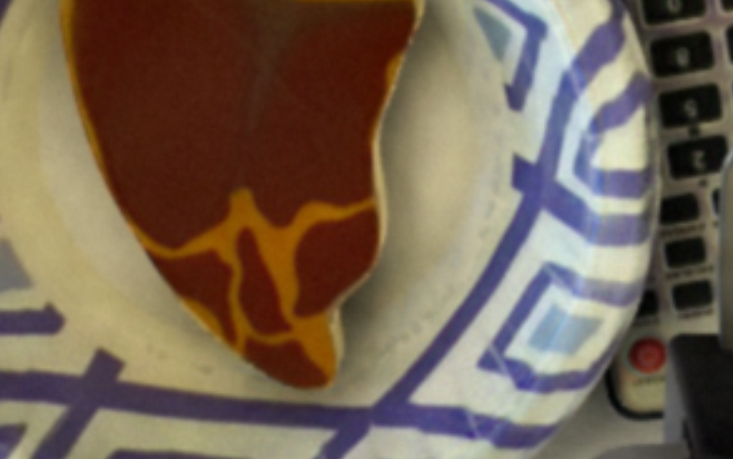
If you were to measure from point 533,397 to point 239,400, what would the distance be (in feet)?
0.220

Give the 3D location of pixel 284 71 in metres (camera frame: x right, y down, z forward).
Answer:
(-0.015, -0.029, 0.248)

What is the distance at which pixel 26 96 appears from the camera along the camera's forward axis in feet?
0.892

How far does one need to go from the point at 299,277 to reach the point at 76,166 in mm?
54

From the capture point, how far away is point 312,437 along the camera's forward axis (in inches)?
10.54

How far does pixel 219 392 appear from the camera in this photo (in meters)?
0.279

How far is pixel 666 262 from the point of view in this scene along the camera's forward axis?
0.814 feet

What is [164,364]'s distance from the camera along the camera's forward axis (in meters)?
0.281

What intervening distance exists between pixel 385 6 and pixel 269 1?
0.069ft

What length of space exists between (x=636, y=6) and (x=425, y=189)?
0.197 feet

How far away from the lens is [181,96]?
252mm

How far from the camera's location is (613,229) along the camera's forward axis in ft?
0.748

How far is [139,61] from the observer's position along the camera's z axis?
25.1 cm

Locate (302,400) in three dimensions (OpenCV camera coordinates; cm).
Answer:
(-1.3, 3.5, 27.5)
